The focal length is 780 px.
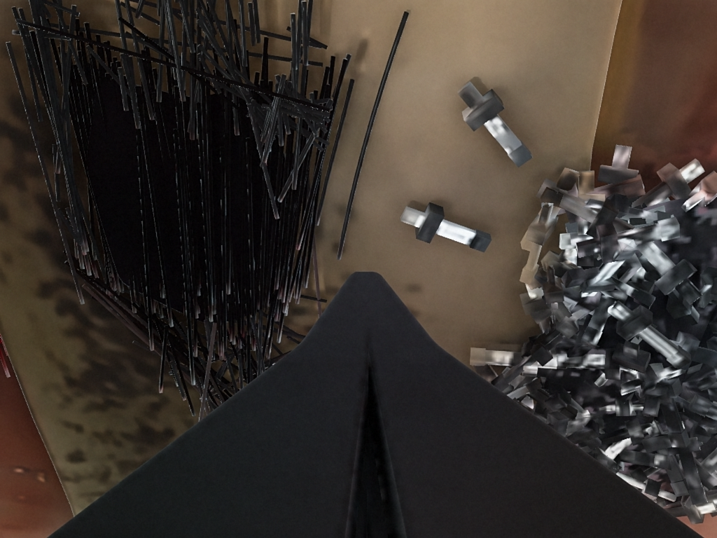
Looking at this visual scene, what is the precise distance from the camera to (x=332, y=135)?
15.4cm

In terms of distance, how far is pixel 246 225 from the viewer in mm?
162

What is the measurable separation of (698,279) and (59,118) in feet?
0.45

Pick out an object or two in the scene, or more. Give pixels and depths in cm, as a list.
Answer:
- short black wire [389,65]: 14.4 cm
- loose connector [469,237]: 16.4 cm

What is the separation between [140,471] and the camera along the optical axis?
0.06 m

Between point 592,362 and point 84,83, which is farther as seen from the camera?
point 592,362

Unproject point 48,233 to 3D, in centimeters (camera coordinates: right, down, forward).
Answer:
(-6.7, -0.8, 16.7)

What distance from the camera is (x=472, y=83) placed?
147 mm

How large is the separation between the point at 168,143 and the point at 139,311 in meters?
0.04

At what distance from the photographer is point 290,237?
164 mm

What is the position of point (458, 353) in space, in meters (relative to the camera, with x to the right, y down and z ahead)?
(0.024, 0.020, 0.188)

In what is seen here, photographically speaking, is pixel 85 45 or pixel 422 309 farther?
pixel 422 309

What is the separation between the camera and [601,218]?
15.4cm

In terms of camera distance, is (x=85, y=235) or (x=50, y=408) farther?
(x=50, y=408)

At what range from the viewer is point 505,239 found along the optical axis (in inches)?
6.62

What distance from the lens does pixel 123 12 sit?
14.0 centimetres

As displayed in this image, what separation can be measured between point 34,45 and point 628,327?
0.422ft

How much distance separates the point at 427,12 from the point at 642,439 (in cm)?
12.0
